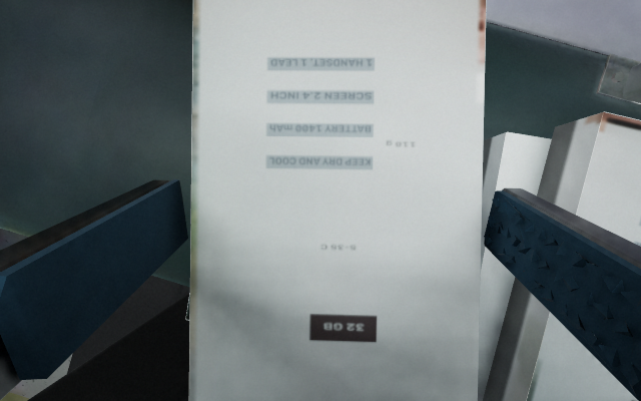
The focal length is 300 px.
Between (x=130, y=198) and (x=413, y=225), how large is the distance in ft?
0.254

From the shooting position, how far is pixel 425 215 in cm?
9.0

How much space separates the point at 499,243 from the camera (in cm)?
8.6

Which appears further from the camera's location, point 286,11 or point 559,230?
point 286,11

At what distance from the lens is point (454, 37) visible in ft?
0.291

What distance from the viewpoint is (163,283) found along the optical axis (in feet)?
2.156

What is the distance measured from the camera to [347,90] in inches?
3.54

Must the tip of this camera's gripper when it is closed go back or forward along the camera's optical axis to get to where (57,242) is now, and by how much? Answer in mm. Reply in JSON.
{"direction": "back", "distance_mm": 41}

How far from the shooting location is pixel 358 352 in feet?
0.298

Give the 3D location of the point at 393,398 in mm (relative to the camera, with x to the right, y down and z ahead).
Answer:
(22, 60, 91)

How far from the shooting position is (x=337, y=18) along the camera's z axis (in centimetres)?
9.0

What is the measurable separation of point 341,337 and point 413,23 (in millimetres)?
96

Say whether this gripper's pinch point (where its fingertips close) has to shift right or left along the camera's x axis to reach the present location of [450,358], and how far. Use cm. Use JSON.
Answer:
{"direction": "right", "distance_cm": 3.5}

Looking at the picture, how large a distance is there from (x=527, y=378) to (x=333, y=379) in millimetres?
80

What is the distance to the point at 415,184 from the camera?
90 mm

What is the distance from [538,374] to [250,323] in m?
0.109

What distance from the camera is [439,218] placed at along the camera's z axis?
0.294 feet

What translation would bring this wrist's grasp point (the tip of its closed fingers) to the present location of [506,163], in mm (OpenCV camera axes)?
(81, -21, 42)

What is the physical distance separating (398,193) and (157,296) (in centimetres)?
71.5

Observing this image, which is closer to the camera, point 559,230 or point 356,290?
point 559,230

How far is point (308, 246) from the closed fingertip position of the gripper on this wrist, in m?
0.012

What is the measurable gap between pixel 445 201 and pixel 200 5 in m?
0.094

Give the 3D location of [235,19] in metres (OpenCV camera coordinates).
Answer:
(-0.026, -0.055, 0.091)

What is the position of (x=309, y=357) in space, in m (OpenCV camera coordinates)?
(-0.003, 0.048, 0.091)

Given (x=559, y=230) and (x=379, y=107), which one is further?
(x=379, y=107)
